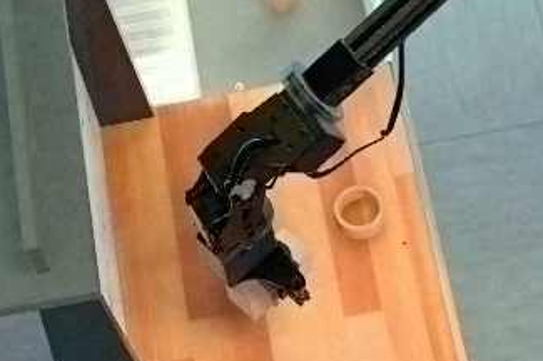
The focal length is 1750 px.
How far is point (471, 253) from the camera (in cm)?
198.3
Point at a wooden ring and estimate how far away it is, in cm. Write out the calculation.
Pixel: (358, 231)
Edges: (360, 185), (360, 238)
Apparent size = 238 - 185 = 53 px
Real size ≈ 4.4 cm
Depth = focal length × real size / apparent size = 1750 × 4.4 / 53 = 145.3 cm
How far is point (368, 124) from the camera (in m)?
1.439
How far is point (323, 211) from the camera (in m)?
1.405
